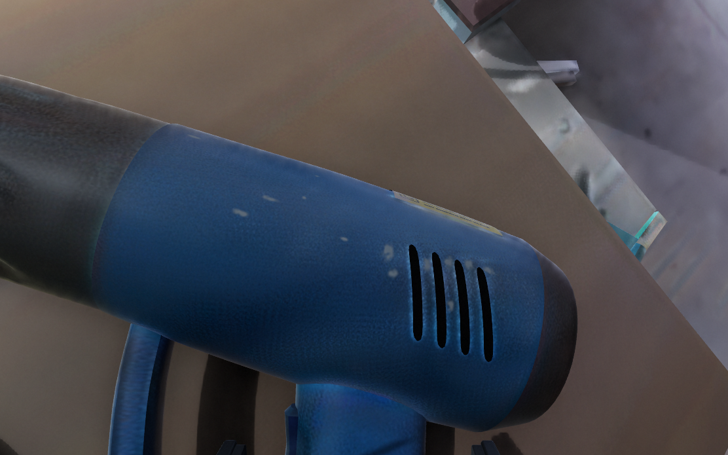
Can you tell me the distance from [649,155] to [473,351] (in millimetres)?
1596

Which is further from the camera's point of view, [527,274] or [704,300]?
[704,300]

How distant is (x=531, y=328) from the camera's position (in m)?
0.125

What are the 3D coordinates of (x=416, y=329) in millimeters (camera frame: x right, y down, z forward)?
(16, 31, 119)

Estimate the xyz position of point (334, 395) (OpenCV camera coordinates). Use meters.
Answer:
(-0.009, 0.053, 0.124)

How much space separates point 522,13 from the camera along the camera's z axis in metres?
1.381

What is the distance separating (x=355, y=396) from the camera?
4.91 inches

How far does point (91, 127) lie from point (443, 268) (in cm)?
10.9

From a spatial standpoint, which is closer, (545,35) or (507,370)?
(507,370)

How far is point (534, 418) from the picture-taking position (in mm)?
136

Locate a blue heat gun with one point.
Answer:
[457,345]

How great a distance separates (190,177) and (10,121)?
0.156 feet

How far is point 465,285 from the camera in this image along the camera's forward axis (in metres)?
0.124

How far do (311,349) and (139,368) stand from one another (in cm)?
5.3

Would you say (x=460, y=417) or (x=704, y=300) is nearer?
(x=460, y=417)

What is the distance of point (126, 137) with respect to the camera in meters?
0.116

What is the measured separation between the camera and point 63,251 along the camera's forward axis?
0.353ft

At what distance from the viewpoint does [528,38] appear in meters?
1.360
